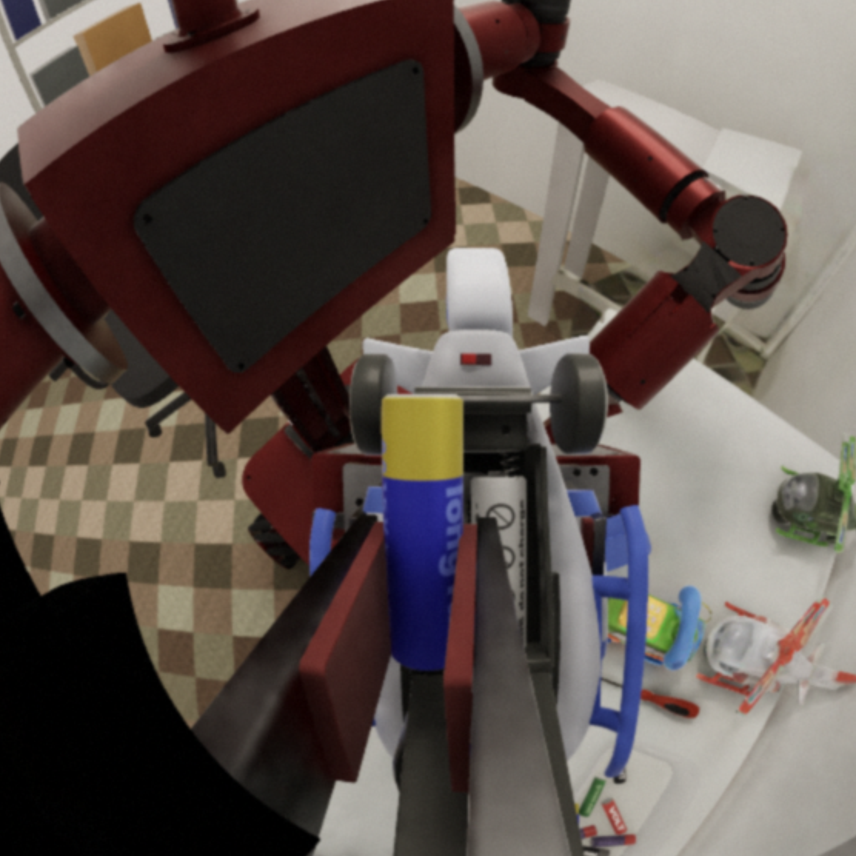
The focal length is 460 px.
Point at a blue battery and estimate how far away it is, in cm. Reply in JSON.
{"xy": [419, 531], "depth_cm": 7.0}
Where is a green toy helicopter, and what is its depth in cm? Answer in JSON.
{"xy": [807, 504], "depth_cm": 43.7}
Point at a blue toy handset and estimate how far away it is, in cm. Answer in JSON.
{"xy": [684, 650], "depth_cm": 35.4}
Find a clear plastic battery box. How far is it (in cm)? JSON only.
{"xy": [667, 779], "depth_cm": 34.1}
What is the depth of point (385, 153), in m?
0.313
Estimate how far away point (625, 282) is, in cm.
187.0
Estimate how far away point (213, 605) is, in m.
1.148
